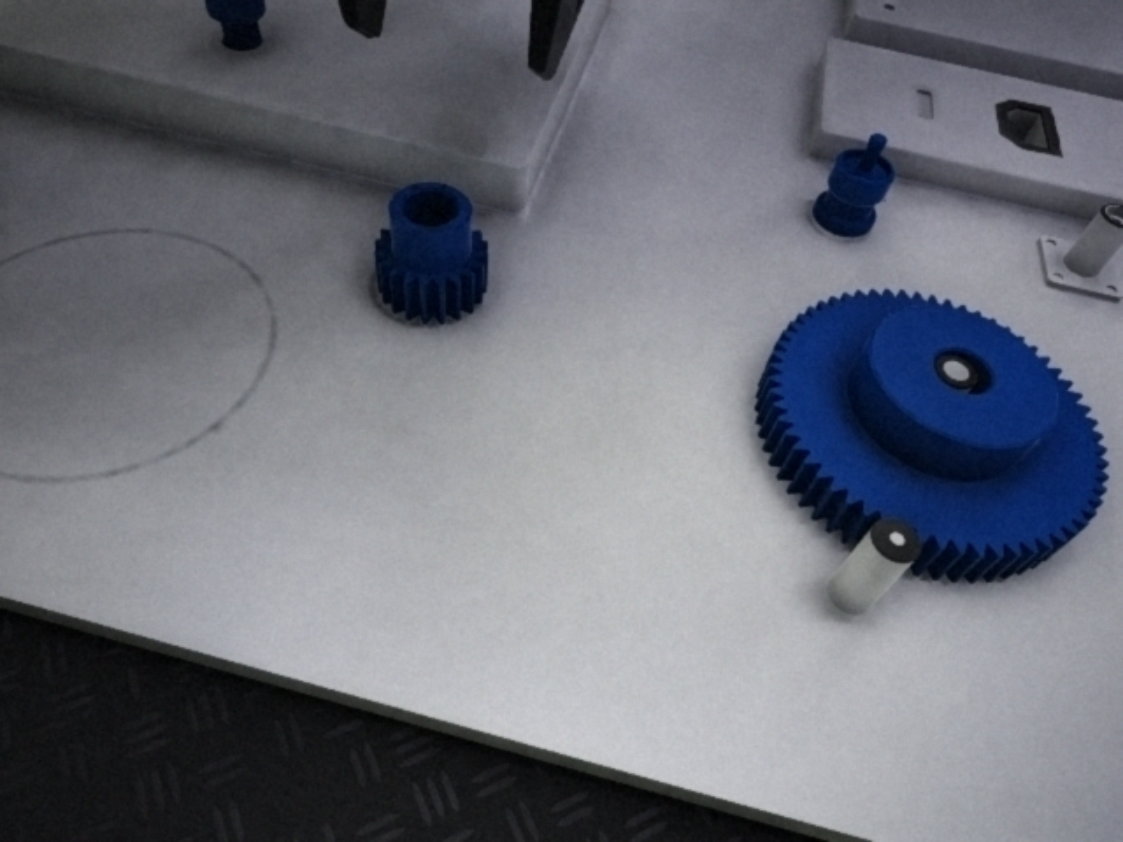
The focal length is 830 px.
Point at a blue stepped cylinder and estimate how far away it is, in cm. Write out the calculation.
Location: (848, 174)
Endpoints: (833, 234), (883, 135)
Size in the image = √((883 − 833)² + (234 − 135)²) = 111 px
Real size ≈ 2.4 cm
Depth = focal length × real size / size in the image = 830 × 2.4 / 111 = 17.9 cm
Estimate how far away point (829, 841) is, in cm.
12.0
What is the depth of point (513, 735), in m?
0.119
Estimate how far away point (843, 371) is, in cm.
15.6
